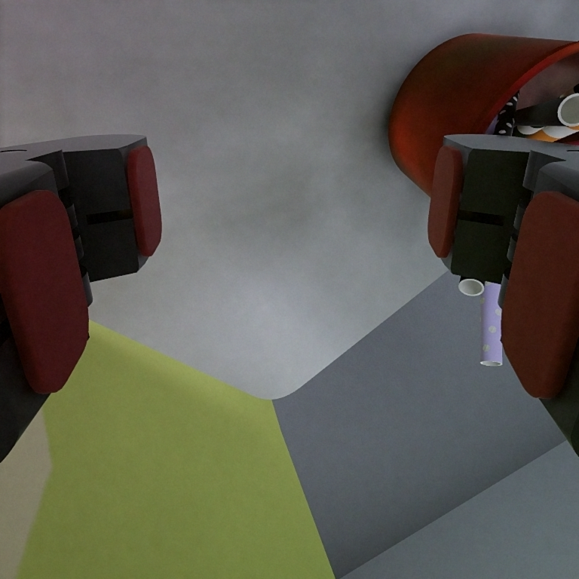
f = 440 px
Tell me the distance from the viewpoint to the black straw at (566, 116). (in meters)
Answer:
0.153 m
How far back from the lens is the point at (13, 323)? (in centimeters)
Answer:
6.8 cm
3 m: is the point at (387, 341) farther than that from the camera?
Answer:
no
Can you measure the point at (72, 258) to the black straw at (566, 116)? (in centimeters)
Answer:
16.5 cm
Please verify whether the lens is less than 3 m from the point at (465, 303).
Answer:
yes
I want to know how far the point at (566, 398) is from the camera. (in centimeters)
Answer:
7.0 cm
